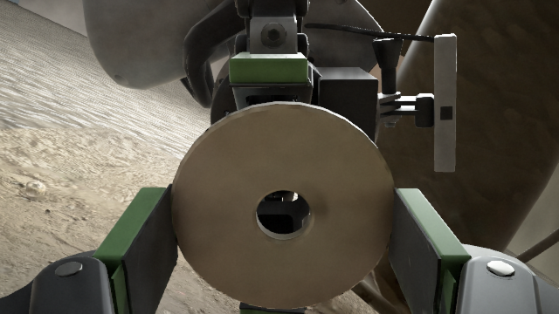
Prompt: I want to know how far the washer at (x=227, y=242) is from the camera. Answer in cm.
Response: Approximately 11.9 cm.

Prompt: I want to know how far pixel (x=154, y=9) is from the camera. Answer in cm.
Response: Approximately 33.0 cm.

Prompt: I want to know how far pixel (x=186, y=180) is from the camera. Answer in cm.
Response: Approximately 11.3 cm.

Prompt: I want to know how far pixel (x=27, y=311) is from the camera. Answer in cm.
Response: Approximately 7.4 cm.

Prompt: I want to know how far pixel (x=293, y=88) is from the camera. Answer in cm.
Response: Approximately 18.3 cm.

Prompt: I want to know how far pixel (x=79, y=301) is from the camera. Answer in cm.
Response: Approximately 6.6 cm.

